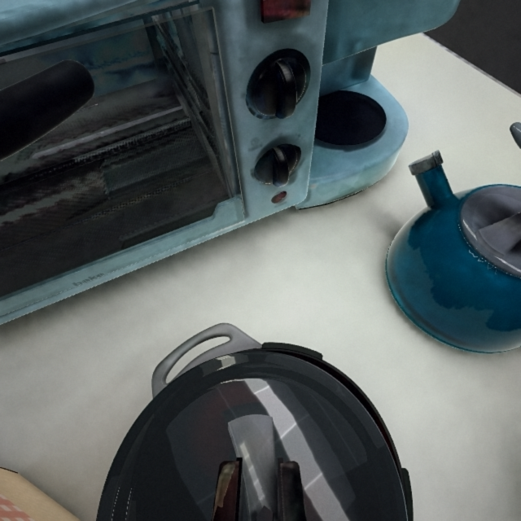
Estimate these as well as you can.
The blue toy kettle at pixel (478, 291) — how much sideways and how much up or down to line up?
The in-plane displacement between the gripper axis and the blue toy kettle at pixel (478, 291) amounts to 5.4 in right and 0.9 in up.

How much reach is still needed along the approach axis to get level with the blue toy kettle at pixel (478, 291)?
For the fingertips to be even with the blue toy kettle at pixel (478, 291), the arm must advance 4.2 in.

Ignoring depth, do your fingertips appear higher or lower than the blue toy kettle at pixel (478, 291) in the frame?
The fingertips are lower in the frame.

